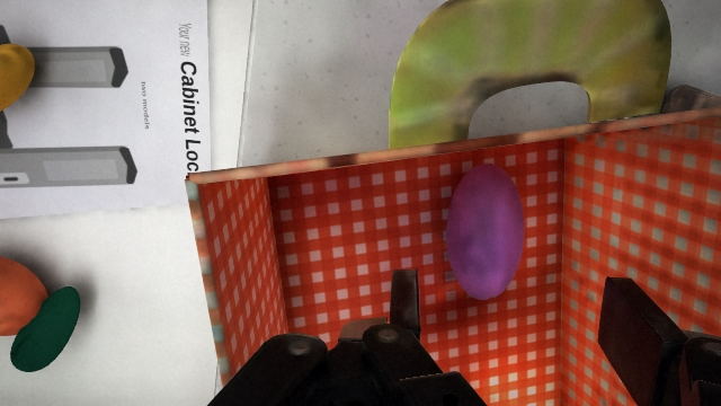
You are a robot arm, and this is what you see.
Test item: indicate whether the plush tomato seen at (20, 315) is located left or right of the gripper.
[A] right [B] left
B

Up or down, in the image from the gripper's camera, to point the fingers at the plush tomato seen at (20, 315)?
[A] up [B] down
B

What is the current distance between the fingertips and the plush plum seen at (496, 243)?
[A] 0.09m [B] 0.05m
B

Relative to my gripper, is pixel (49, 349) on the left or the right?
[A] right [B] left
B

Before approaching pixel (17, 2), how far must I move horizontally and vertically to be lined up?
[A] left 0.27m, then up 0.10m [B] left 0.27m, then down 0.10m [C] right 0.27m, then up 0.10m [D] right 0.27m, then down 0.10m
A

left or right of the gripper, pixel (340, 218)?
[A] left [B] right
A

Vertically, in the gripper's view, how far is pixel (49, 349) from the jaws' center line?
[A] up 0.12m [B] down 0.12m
B

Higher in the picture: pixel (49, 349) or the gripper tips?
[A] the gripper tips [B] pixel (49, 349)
A

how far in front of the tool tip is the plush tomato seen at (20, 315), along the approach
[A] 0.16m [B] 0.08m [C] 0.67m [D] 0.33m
A

